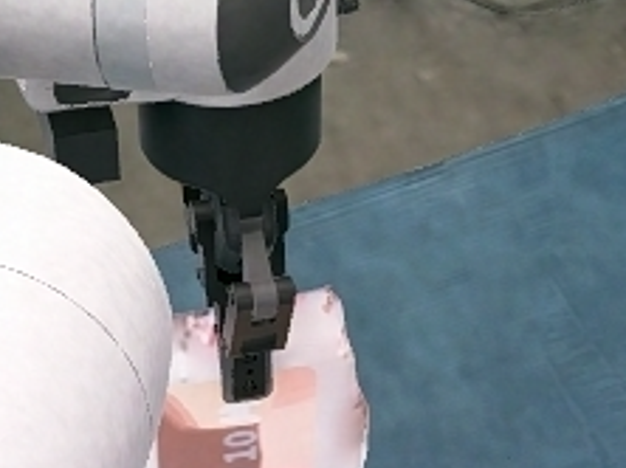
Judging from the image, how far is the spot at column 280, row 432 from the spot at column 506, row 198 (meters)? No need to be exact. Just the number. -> 0.5
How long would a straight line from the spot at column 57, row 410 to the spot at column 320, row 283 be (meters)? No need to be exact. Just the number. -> 1.0
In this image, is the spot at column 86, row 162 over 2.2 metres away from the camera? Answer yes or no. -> no
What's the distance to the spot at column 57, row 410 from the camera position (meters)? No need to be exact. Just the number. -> 0.9
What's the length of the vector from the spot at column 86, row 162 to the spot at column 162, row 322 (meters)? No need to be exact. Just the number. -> 0.3
